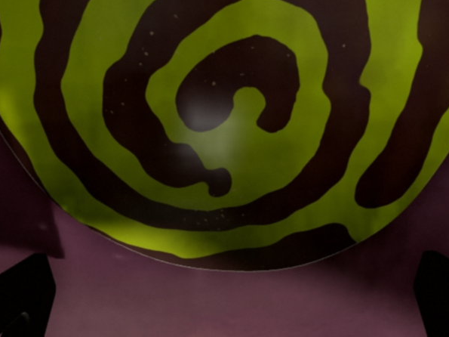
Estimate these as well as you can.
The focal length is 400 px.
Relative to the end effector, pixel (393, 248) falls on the right.
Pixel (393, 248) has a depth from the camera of 0.118 m.
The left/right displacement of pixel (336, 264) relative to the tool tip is 0.030 m to the right.
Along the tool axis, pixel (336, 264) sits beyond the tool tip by 0.008 m.
